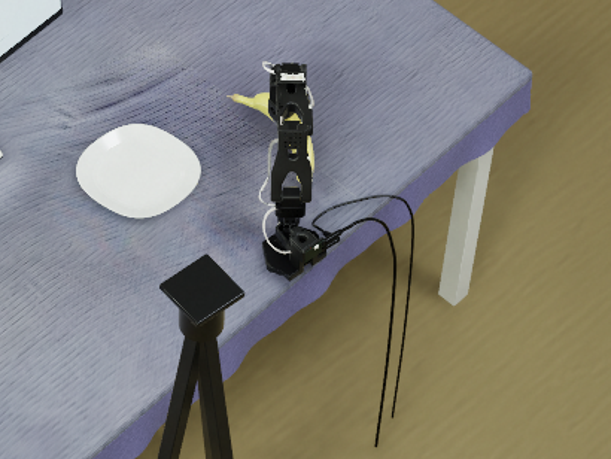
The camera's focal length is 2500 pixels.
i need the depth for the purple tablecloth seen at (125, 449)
Roughly 4.19 m.
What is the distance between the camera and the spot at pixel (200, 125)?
Roughly 4.51 m.
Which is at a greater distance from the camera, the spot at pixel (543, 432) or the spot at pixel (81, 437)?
The spot at pixel (543, 432).
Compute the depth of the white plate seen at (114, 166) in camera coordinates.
Roughly 4.44 m.
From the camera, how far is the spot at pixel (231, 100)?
Roughly 4.55 m.
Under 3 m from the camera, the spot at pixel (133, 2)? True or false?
False.
